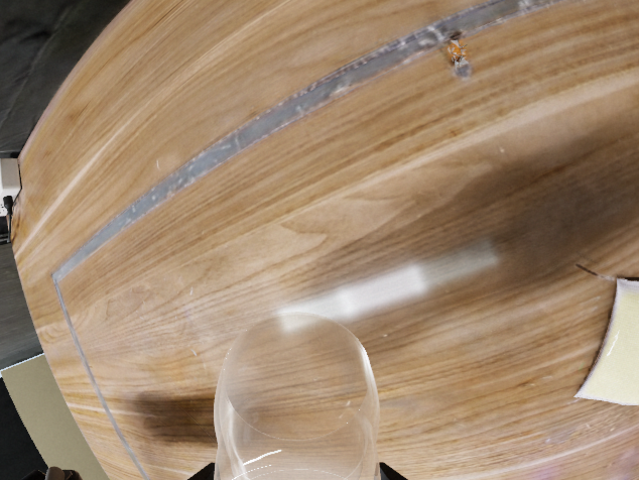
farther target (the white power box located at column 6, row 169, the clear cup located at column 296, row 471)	white power box
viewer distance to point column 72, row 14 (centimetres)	25.3
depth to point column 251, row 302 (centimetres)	28.3
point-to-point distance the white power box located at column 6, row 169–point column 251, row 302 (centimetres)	57.9
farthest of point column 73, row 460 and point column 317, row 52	point column 73, row 460
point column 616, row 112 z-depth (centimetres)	15.9
